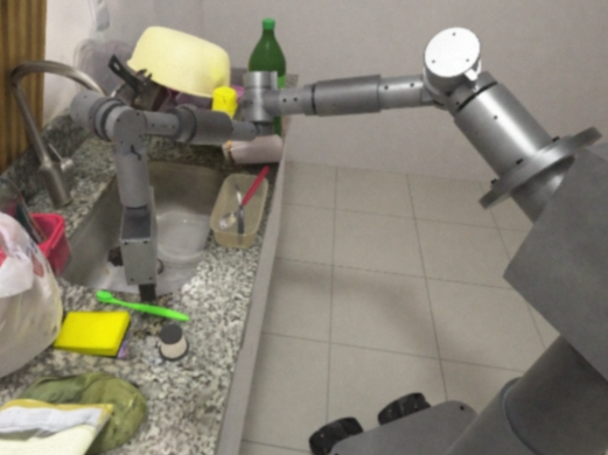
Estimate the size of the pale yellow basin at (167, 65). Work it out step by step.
Physical size ≈ 27.0 cm
Edge pixels: (136, 43), (229, 81)
Size in pixels = √((229 - 136)² + (81 - 43)²) = 100 px
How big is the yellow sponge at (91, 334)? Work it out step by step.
Physical size ≈ 11.5 cm
Edge pixels: (57, 334), (126, 334)
Size in pixels = 126 - 57 = 69 px
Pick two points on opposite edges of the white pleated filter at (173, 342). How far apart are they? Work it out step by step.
Physical size ≈ 6.2 cm
Edge pixels: (173, 324), (173, 361)
Size in pixels = 361 - 324 = 37 px
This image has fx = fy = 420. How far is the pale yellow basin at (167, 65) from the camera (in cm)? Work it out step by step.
Distance from the camera = focal length × physical size / size in pixels = 420 × 27.0 / 100 = 113.4 cm
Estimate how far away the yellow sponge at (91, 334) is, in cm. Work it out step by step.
Distance from the camera = focal length × physical size / size in pixels = 420 × 11.5 / 69 = 70.0 cm
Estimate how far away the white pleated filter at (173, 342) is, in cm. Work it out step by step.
Distance from the camera = focal length × physical size / size in pixels = 420 × 6.2 / 37 = 70.4 cm
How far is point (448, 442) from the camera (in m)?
1.190
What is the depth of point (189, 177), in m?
1.144
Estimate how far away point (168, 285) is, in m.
1.054
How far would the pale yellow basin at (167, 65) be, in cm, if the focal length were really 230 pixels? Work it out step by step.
Distance from the camera = focal length × physical size / size in pixels = 230 × 27.0 / 100 = 62.1 cm
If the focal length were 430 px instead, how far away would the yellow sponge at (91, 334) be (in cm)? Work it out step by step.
Distance from the camera = focal length × physical size / size in pixels = 430 × 11.5 / 69 = 71.7 cm
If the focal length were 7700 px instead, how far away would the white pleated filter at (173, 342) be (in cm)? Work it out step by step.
Distance from the camera = focal length × physical size / size in pixels = 7700 × 6.2 / 37 = 1290.3 cm
